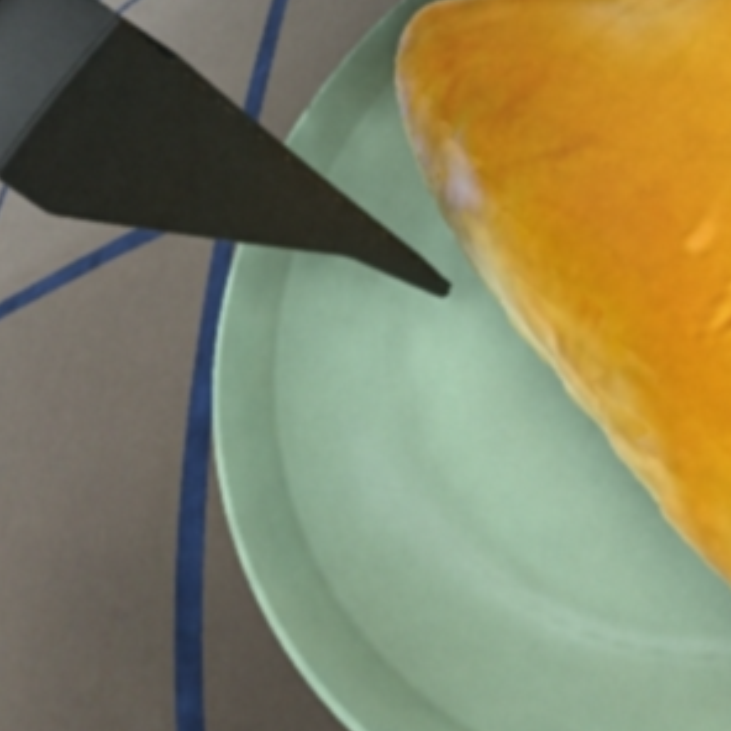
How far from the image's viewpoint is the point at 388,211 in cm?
15.4

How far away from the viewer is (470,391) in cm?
13.1

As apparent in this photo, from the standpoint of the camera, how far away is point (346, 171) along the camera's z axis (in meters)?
0.15

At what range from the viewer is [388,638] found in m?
0.11

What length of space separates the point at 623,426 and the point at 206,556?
120mm

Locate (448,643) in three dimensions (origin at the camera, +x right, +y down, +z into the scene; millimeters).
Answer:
(11, 47, 106)

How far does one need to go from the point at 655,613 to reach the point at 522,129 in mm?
80

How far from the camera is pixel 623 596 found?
10.1cm

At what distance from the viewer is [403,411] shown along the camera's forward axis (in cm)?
13.7

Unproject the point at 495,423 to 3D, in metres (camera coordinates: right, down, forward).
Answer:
(0.024, 0.011, 0.126)

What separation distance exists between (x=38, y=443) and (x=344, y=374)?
154mm

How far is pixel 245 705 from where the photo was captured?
0.468 ft

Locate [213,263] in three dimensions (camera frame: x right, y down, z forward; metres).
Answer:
(-0.048, -0.030, 0.205)

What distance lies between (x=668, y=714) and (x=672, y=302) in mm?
61

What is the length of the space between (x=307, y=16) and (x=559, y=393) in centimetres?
19.2

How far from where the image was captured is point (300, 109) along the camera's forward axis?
0.21 m

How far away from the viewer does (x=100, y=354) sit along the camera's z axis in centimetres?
22.8
